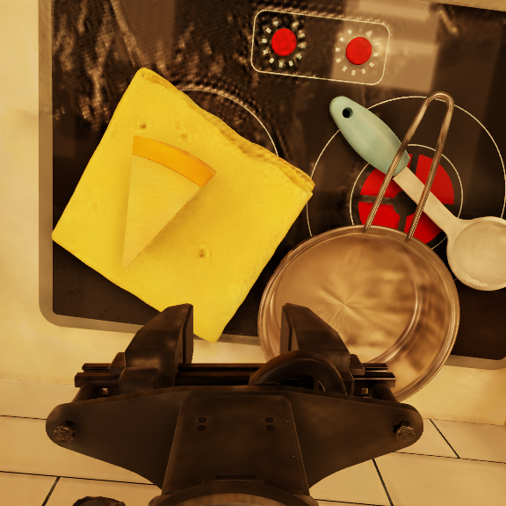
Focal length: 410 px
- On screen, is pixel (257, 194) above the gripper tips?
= yes
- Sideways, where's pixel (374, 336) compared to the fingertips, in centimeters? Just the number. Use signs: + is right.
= 7.9
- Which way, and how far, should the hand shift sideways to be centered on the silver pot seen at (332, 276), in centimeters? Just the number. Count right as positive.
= 5.3
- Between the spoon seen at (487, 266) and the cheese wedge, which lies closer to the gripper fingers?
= cheese wedge
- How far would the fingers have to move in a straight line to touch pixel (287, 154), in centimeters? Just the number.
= 9.5
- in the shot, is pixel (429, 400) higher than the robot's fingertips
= no
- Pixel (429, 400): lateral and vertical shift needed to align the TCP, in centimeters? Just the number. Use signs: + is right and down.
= [11.8, 7.2]
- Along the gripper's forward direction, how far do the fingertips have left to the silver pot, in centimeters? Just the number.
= 5.3
